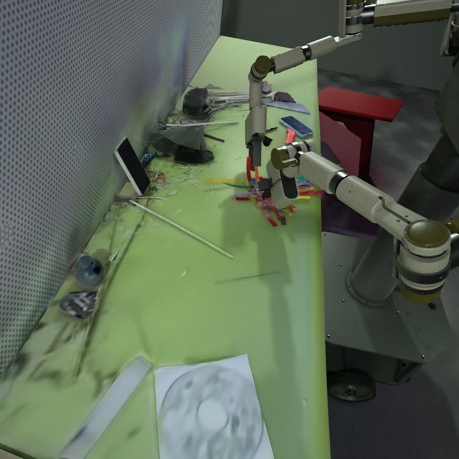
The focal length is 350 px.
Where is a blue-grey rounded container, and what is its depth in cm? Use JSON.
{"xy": [95, 274], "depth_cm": 79.0}
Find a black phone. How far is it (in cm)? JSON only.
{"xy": [122, 147], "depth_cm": 97.6}
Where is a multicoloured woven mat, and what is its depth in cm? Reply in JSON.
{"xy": [253, 184], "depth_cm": 115.6}
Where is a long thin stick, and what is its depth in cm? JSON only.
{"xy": [157, 214], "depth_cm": 99.8}
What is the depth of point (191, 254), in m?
0.919
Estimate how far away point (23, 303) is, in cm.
67.0
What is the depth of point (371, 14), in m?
1.116
